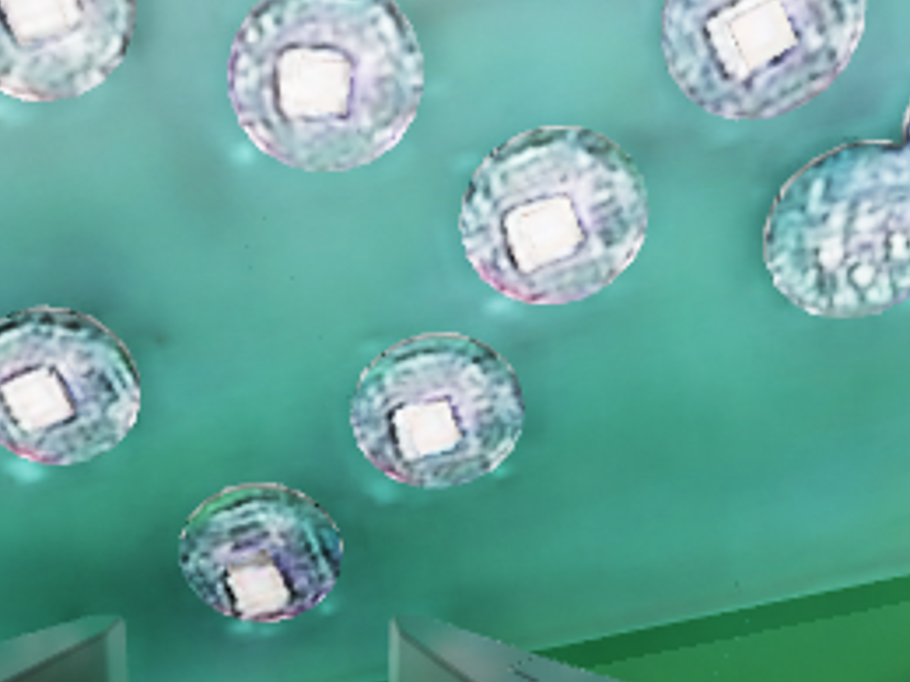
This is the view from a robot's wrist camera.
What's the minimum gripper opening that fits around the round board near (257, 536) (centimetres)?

2.1 centimetres

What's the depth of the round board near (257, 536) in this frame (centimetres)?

18.5 centimetres

